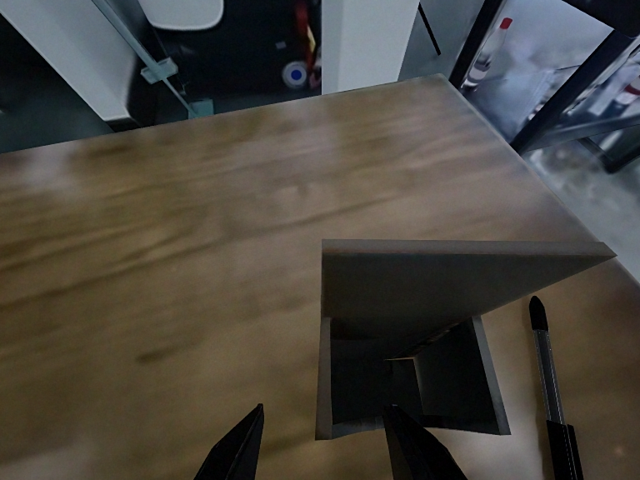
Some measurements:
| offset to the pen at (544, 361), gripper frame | Right: 18 centimeters; down: 5 centimeters; forward: 9 centimeters. |
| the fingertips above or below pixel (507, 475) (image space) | Above. |
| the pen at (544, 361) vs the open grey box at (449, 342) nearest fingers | The open grey box. |
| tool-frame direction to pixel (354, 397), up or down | Move the gripper down. |
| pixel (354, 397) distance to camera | 17 centimeters. |
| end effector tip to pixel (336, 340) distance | 6 centimeters. |
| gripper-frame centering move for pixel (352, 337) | Right: 2 centimeters; down: 1 centimeter. |
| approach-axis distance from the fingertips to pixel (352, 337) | 6 centimeters. |
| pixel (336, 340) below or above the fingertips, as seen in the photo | Above. |
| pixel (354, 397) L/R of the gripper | Right. |
